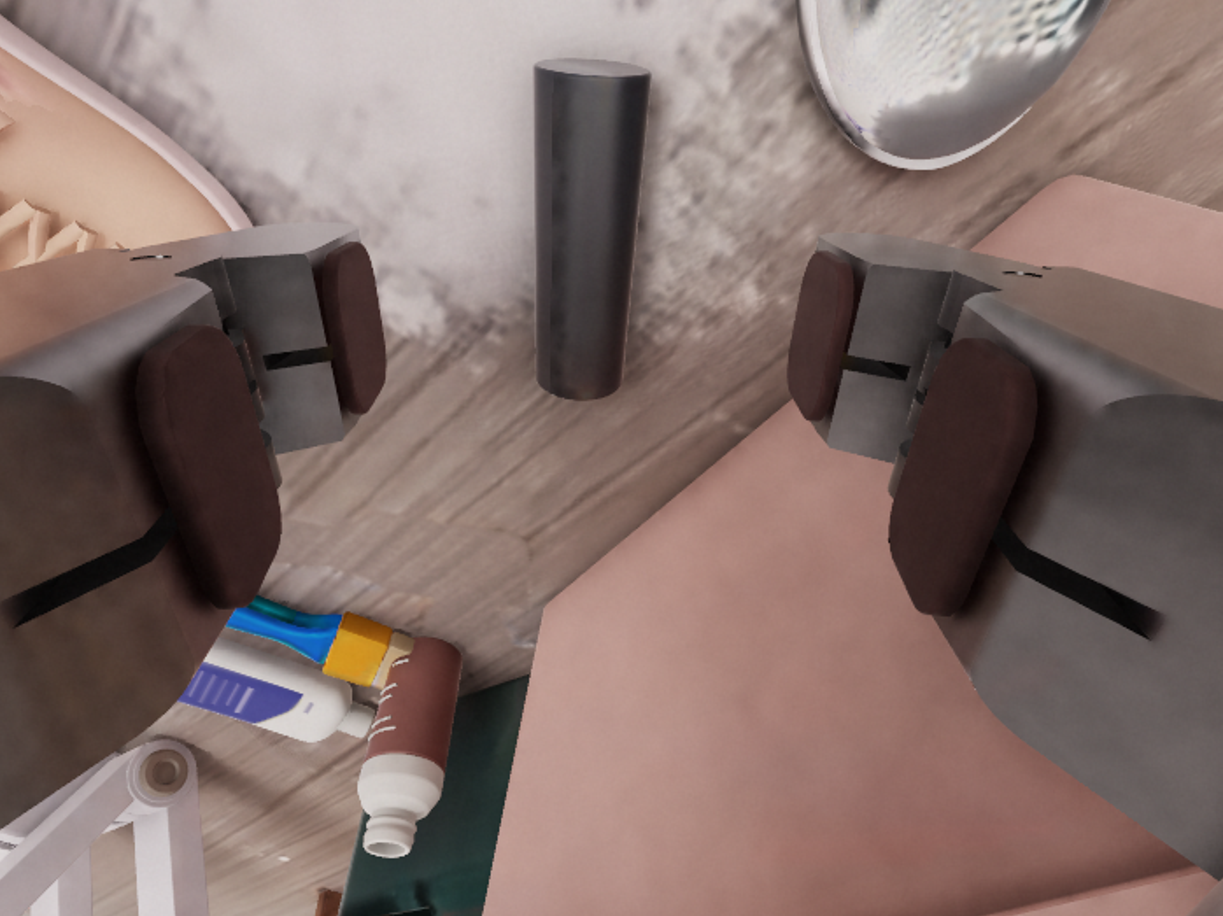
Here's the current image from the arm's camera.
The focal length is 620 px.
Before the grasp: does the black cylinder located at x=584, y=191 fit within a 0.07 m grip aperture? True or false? true
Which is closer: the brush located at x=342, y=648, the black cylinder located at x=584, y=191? the black cylinder
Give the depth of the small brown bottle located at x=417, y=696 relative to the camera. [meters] 0.313 m
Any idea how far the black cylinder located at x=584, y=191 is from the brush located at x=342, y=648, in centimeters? 25.7 cm
